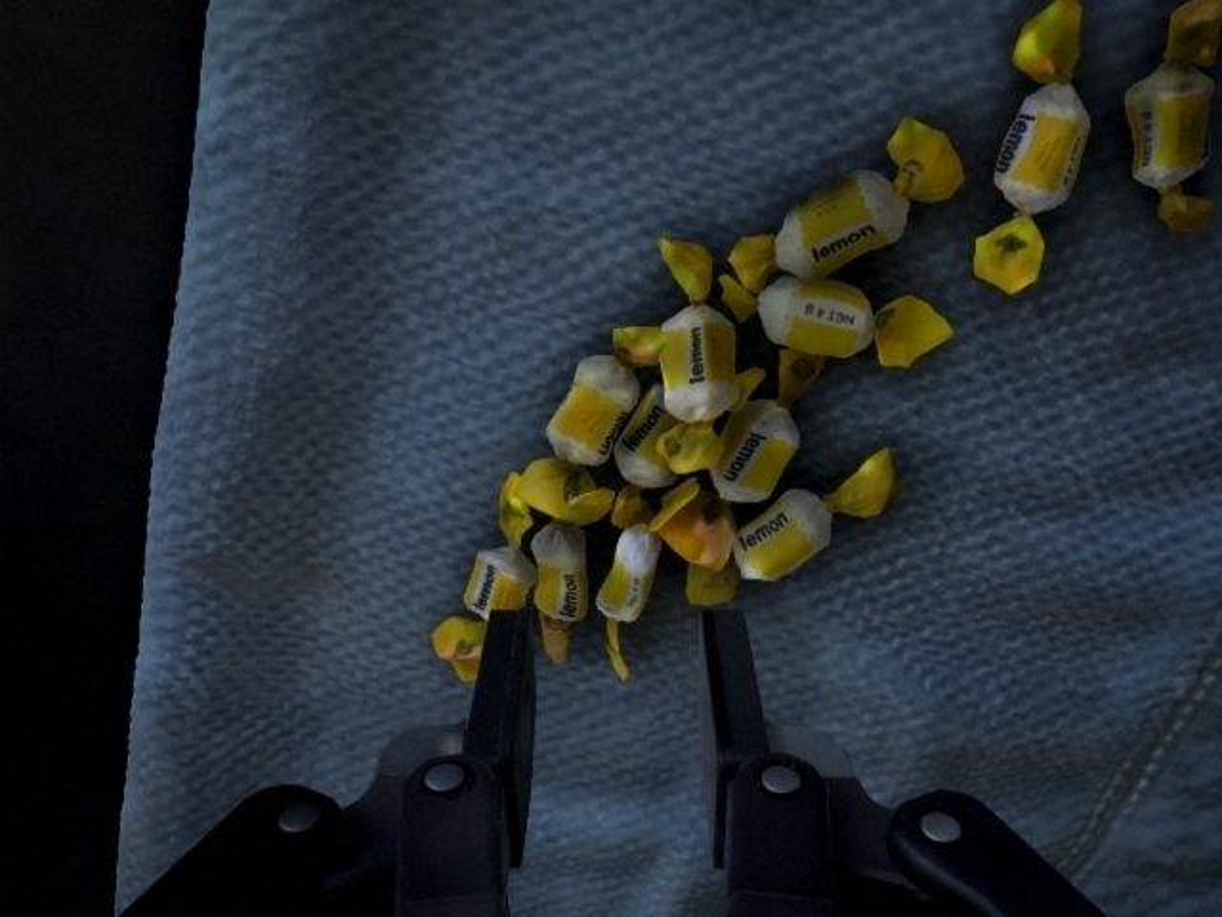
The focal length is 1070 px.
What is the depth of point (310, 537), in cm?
27.0
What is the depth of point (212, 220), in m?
0.23
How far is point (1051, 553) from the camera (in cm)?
26.9
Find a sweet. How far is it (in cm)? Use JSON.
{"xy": [1182, 115], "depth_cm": 21.0}
